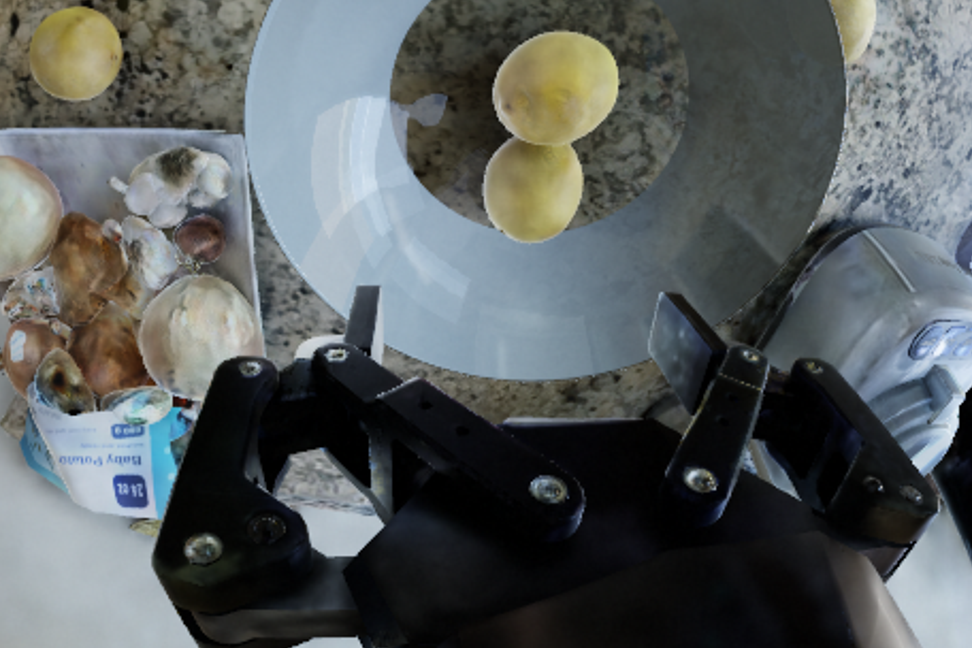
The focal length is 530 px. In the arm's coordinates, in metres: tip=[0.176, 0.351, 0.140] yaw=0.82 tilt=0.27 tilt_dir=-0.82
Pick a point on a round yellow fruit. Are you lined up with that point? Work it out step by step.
Round yellow fruit: at (77, 54)
Where the gripper would land: (484, 106)
Error right in the image ≈ -0.230 m
Error up in the image ≈ 0.056 m
Image right, in the arm's axes = (cos(yaw), sin(yaw)) = (cos(0.82), sin(0.82)) = (0.682, 0.731)
Image up, in the arm's axes = (-sin(yaw), cos(yaw)) = (-0.731, 0.682)
Move = error right × image right + error up × image up = -0.230 × (0.682, 0.731) + 0.056 × (-0.731, 0.682) = (-0.198, -0.130) m
New position = tip + move = (0.176, 0.351) + (-0.198, -0.130) = (-0.022, 0.221) m
Length of the move = √((-0.198)² + (-0.130)²) = 0.237 m
Lined up (within 0.02 m)? 0.237 ≥ 0.02, so no
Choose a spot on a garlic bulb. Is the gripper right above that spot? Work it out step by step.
Garlic bulb: at (148, 246)
Where the gripper would land: (484, 106)
Error right in the image ≈ -0.220 m
Error up in the image ≈ -0.082 m
Image right, in the arm's axes = (cos(yaw), sin(yaw)) = (cos(0.82), sin(0.82)) = (0.682, 0.731)
Image up, in the arm's axes = (-sin(yaw), cos(yaw)) = (-0.731, 0.682)
Move = error right × image right + error up × image up = -0.220 × (0.682, 0.731) + (-0.082) × (-0.731, 0.682) = (-0.090, -0.217) m
New position = tip + move = (0.176, 0.351) + (-0.090, -0.217) = (0.086, 0.134) m
Length of the move = √((-0.090)² + (-0.217)²) = 0.235 m
Lined up (within 0.02 m)? 0.235 ≥ 0.02, so no
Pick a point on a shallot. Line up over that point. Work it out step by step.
Shallot: at (207, 246)
Where the gripper would land: (484, 106)
Error right in the image ≈ -0.174 m
Error up in the image ≈ -0.083 m
Image right, in the arm's axes = (cos(yaw), sin(yaw)) = (cos(0.82), sin(0.82)) = (0.682, 0.731)
Image up, in the arm's axes = (-sin(yaw), cos(yaw)) = (-0.731, 0.682)
Move = error right × image right + error up × image up = -0.174 × (0.682, 0.731) + (-0.083) × (-0.731, 0.682) = (-0.058, -0.184) m
New position = tip + move = (0.176, 0.351) + (-0.058, -0.184) = (0.118, 0.167) m
Length of the move = √((-0.058)² + (-0.184)²) = 0.193 m
Lined up to begin with (within 0.02 m)? 0.193 ≥ 0.02, so no
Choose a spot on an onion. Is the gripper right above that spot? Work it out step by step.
Onion: at (9, 190)
Where the gripper would land: (484, 106)
Error right in the image ≈ -0.302 m
Error up in the image ≈ -0.019 m
Image right, in the arm's axes = (cos(yaw), sin(yaw)) = (cos(0.82), sin(0.82)) = (0.682, 0.731)
Image up, in the arm's axes = (-sin(yaw), cos(yaw)) = (-0.731, 0.682)
Move = error right × image right + error up × image up = -0.302 × (0.682, 0.731) + (-0.019) × (-0.731, 0.682) = (-0.192, -0.234) m
New position = tip + move = (0.176, 0.351) + (-0.192, -0.234) = (-0.016, 0.117) m
Length of the move = √((-0.192)² + (-0.234)²) = 0.303 m
Lined up (within 0.02 m)? 0.303 ≥ 0.02, so no
